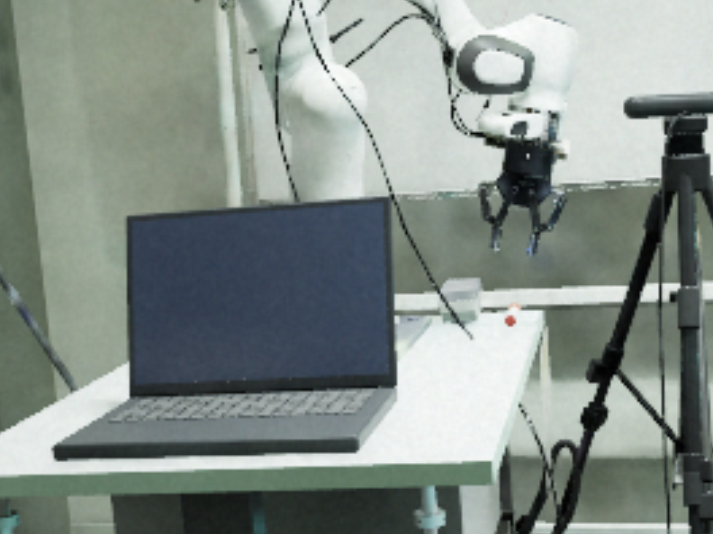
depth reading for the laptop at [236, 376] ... 1.6m
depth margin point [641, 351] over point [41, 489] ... 1.5m
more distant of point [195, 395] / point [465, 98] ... point [465, 98]
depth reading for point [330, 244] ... 1.6m
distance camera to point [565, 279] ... 2.9m
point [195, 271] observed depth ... 1.6m
